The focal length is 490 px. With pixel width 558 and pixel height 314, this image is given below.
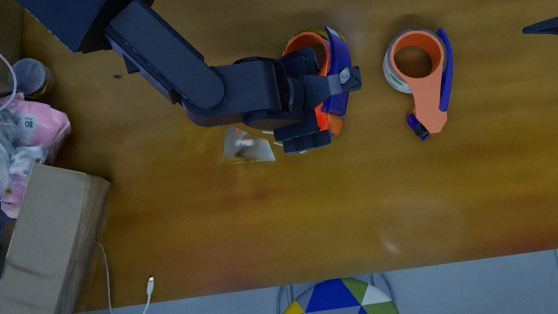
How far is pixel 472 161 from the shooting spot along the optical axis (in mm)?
747

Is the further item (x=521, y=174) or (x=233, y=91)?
(x=521, y=174)

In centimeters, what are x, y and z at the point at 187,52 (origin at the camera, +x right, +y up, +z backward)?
(-10.0, 11.5, -54.3)

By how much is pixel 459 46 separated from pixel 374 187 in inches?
10.15

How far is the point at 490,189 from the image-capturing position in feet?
2.426

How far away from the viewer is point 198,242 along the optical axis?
2.526ft

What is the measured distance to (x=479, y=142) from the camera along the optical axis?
0.749 metres

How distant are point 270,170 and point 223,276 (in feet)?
0.585

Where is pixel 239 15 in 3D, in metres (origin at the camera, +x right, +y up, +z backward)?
(-0.065, 0.232, -0.807)

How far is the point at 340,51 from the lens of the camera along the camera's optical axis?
716 mm

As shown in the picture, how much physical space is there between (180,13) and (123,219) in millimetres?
349

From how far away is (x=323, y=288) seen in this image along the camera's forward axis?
1.066 m

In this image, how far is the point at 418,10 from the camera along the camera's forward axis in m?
0.781

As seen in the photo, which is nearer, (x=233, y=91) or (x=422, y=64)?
(x=233, y=91)

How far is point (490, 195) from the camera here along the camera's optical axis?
739 millimetres

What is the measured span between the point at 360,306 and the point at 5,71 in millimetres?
809

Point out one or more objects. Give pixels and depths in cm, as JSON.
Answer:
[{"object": "long closed cardboard box", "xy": [57, 242], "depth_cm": 69.0}, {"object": "grey scrap", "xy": [236, 147], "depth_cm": 78.0}]

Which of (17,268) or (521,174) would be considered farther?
(521,174)
